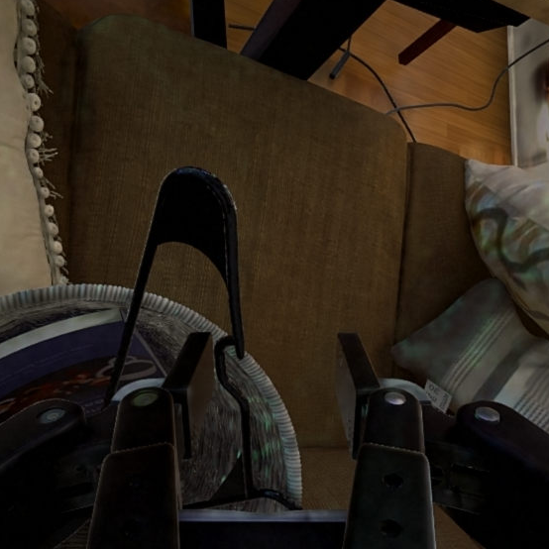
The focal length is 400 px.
* **range to the black hanger near (x=183, y=207):** 20.9 centimetres.
* **greater camera distance (the spot at pixel (x=35, y=292), the spot at pixel (x=432, y=370)):** The spot at pixel (x=432, y=370).
* **range the black hanger near (x=183, y=207) to the spot at pixel (x=432, y=370):** 51.1 centimetres.
* **the spot at pixel (x=67, y=373) depth value:** 34.6 centimetres.
* **the spot at pixel (x=385, y=359) depth:** 67.5 centimetres.
* **the spot at pixel (x=234, y=334) depth (from camera):** 22.9 centimetres.
* **the spot at pixel (x=296, y=217) z distance from camera:** 59.8 centimetres.
